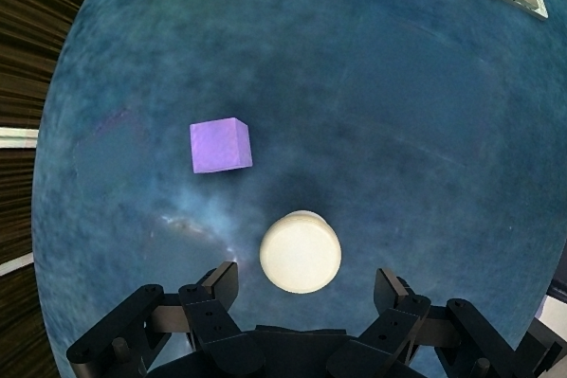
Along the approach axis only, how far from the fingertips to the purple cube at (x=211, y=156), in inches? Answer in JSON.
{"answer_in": 1.4}
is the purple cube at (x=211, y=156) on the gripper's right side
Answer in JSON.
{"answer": false}
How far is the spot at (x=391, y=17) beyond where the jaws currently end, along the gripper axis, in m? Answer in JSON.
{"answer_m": 0.069}
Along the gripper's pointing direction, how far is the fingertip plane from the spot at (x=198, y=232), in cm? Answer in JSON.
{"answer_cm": 7.0}
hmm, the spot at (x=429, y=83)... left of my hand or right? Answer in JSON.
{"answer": "right"}
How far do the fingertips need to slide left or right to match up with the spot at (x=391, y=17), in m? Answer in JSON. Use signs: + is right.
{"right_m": 0.076}
